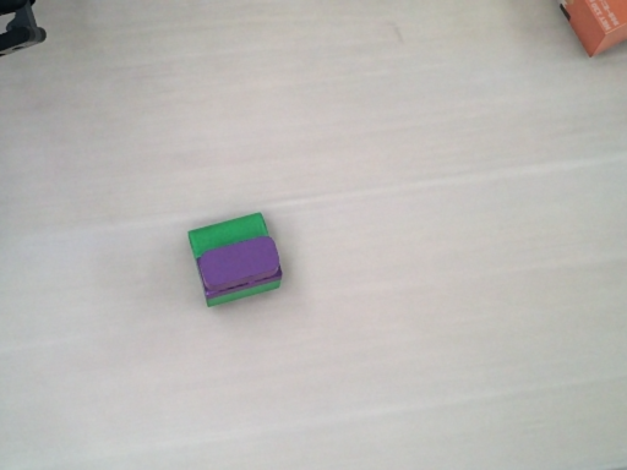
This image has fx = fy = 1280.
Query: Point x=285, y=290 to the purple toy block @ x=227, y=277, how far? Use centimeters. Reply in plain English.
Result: Roughly 9.3 cm in a straight line.
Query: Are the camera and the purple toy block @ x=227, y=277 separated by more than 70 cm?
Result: yep
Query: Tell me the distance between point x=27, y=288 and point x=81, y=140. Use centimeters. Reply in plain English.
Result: It's about 13.4 cm.
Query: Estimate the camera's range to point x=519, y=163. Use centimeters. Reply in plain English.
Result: It's 111.0 cm away.
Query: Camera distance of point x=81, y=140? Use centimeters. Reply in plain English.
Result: Point x=81, y=140 sits about 108.9 cm away.
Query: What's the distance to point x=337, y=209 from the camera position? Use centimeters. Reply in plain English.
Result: It's about 109.0 cm away.
